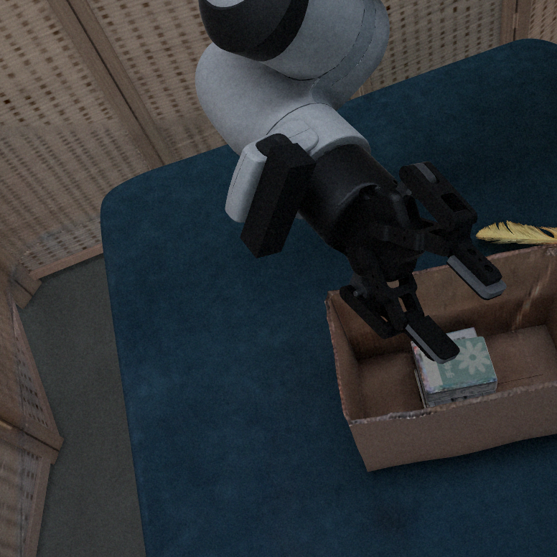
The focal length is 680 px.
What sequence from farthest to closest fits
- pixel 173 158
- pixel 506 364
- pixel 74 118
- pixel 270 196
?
1. pixel 173 158
2. pixel 74 118
3. pixel 506 364
4. pixel 270 196

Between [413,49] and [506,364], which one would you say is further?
[413,49]

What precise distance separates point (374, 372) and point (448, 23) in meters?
1.03

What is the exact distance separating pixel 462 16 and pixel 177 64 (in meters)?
0.64

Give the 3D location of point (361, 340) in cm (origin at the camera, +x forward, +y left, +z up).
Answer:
(75.4, -9.0, -6.7)

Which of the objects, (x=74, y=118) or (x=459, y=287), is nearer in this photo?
(x=459, y=287)

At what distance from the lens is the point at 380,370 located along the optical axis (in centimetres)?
77.4

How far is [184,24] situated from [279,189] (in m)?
0.98

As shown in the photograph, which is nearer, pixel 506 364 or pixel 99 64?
pixel 506 364

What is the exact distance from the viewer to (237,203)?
1.728 ft

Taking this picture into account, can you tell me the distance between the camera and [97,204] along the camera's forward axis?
1.70 metres

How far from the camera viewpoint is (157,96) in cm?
150.9

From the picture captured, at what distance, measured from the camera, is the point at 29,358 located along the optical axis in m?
1.69

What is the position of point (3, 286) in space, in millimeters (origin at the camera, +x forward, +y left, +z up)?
(1767, 717, -20)

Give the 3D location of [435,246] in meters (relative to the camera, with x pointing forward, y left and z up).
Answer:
(0.479, -0.109, 0.022)

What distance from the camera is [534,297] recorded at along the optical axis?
2.338 feet

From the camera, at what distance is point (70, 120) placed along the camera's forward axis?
57.66 inches

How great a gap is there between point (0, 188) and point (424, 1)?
1035 millimetres

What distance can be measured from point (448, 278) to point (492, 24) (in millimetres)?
1123

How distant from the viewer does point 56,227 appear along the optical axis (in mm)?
1724

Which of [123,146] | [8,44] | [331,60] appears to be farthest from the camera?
[123,146]

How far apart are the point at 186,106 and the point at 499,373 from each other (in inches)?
40.96

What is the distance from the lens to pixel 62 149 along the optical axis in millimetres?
1525
